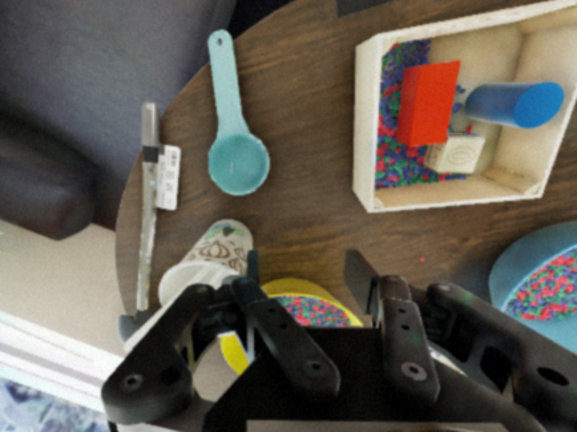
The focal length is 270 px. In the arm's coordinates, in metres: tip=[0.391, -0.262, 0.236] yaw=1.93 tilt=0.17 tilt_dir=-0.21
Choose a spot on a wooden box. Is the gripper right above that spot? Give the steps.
Wooden box: at (484, 40)
Going straight down, the gripper lands at: (293, 187)
Gap right in the image: about 0.143 m
Gap up in the image: about 0.130 m
Image right, in the arm's axes = (cos(yaw), sin(yaw)) = (cos(1.93), sin(1.93)) = (-0.352, 0.936)
Image up, in the arm's axes = (-sin(yaw), cos(yaw)) = (-0.936, -0.352)
Move = gap right * image right + gap up * image up = 0.143 * (-0.352, 0.936) + 0.130 * (-0.936, -0.352) = (-0.172, 0.088) m
New position = tip + move = (0.391, -0.262) + (-0.172, 0.088) = (0.219, -0.174) m
Length of the move = sqrt((-0.172)^2 + 0.088^2) = 0.193 m
Lined up (within 0.02 m)? 0.193 >= 0.02, so no
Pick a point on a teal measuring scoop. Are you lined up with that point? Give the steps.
Teal measuring scoop: at (246, 156)
Going straight down, the gripper lands at: (293, 187)
Gap right in the image: about -0.052 m
Gap up in the image: about 0.033 m
Image right, in the arm's axes = (cos(yaw), sin(yaw)) = (cos(1.93), sin(1.93)) = (-0.352, 0.936)
Image up, in the arm's axes = (-sin(yaw), cos(yaw)) = (-0.936, -0.352)
Move = gap right * image right + gap up * image up = -0.052 * (-0.352, 0.936) + 0.033 * (-0.936, -0.352) = (-0.013, -0.060) m
New position = tip + move = (0.391, -0.262) + (-0.013, -0.060) = (0.378, -0.322) m
Length of the move = sqrt((-0.013)^2 + (-0.060)^2) = 0.061 m
Lined up (within 0.02 m)? 0.061 >= 0.02, so no
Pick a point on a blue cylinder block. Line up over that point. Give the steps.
Blue cylinder block: at (505, 99)
Going straight down, the gripper lands at: (293, 187)
Gap right in the image: about 0.144 m
Gap up in the image: about 0.089 m
Image right, in the arm's axes = (cos(yaw), sin(yaw)) = (cos(1.93), sin(1.93)) = (-0.352, 0.936)
Image up, in the arm's axes = (-sin(yaw), cos(yaw)) = (-0.936, -0.352)
Move = gap right * image right + gap up * image up = 0.144 * (-0.352, 0.936) + 0.089 * (-0.936, -0.352) = (-0.134, 0.103) m
New position = tip + move = (0.391, -0.262) + (-0.134, 0.103) = (0.257, -0.159) m
Length of the move = sqrt((-0.134)^2 + 0.103^2) = 0.169 m
Lined up already (within 0.02 m)? 0.169 >= 0.02, so no
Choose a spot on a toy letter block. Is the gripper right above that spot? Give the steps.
Toy letter block: at (456, 152)
Going straight down, the gripper lands at: (293, 187)
Gap right in the image: about 0.131 m
Gap up in the image: about 0.048 m
Image right, in the arm's axes = (cos(yaw), sin(yaw)) = (cos(1.93), sin(1.93)) = (-0.352, 0.936)
Image up, in the arm's axes = (-sin(yaw), cos(yaw)) = (-0.936, -0.352)
Move = gap right * image right + gap up * image up = 0.131 * (-0.352, 0.936) + 0.048 * (-0.936, -0.352) = (-0.091, 0.106) m
New position = tip + move = (0.391, -0.262) + (-0.091, 0.106) = (0.300, -0.156) m
Length of the move = sqrt((-0.091)^2 + 0.106^2) = 0.140 m
Lined up (within 0.02 m)? 0.140 >= 0.02, so no
